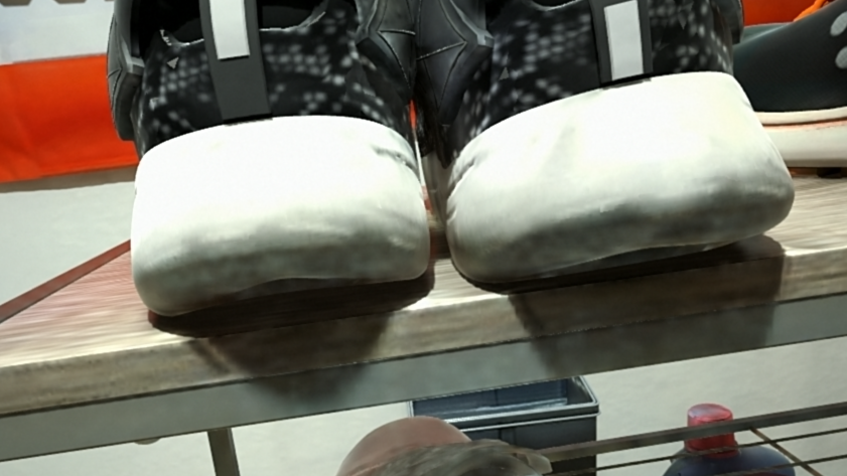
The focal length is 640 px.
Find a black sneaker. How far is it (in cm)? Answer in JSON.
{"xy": [261, 62], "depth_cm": 13.8}
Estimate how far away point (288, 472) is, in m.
0.872
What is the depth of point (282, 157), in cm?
13.6
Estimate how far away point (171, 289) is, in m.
0.146
